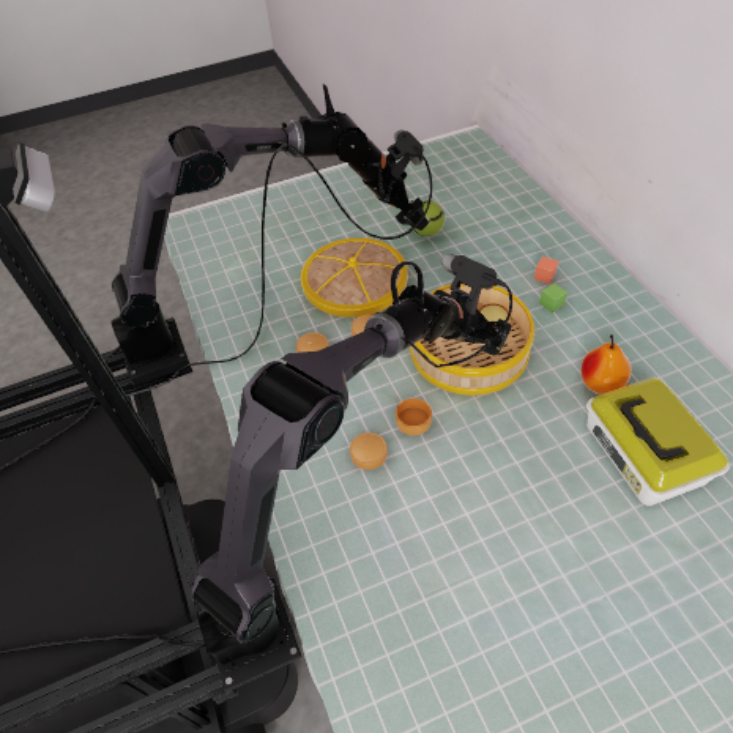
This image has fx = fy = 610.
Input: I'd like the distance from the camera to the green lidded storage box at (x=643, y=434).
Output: Approximately 35.7 inches.
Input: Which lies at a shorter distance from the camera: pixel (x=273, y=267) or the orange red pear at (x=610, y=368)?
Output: The closer one is the orange red pear at (x=610, y=368).
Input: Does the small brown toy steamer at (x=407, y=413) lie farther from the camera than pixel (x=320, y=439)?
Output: yep
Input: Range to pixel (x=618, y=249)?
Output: Close to 50.0 inches.
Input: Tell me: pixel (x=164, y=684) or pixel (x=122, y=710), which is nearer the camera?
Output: Pixel (x=122, y=710), by the look of it.
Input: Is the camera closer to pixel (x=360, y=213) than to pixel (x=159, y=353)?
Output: nope
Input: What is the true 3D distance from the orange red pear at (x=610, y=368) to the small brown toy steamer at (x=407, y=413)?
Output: approx 13.5 inches
